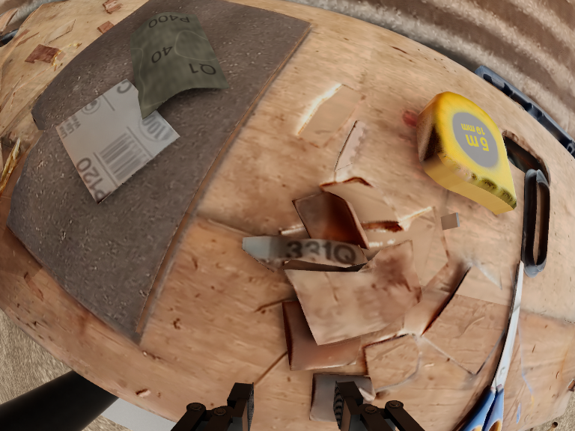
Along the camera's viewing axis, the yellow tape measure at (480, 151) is 14 centimeters out.
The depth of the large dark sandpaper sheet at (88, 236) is 14 centimeters.
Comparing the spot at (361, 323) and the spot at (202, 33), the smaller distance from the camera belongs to the spot at (361, 323).
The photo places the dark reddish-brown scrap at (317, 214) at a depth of 15 centimeters.
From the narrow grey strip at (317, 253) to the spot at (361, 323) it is 5 centimeters.
